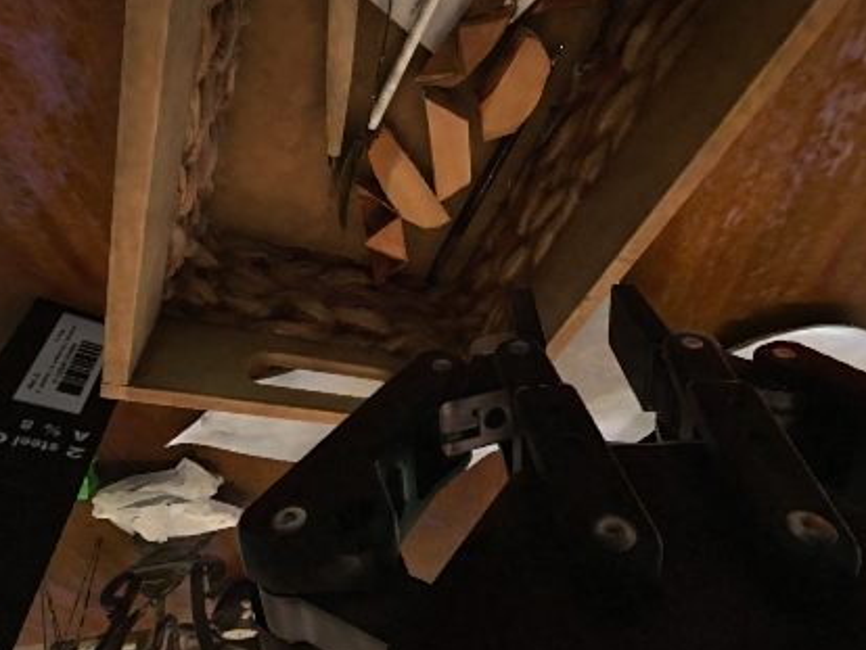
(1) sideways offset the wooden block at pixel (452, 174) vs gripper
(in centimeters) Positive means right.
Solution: -4.1
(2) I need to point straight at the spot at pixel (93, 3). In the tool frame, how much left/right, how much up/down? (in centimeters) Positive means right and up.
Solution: (-20.1, +10.1)
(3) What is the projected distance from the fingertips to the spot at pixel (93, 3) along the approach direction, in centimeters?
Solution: 10.9
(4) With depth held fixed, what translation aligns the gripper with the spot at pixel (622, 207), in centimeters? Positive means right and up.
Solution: (+3.3, +1.8)
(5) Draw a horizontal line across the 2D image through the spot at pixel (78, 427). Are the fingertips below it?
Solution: no
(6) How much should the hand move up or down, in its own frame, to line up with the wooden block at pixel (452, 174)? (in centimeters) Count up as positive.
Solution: +1.9
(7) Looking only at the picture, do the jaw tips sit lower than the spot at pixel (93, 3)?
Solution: yes
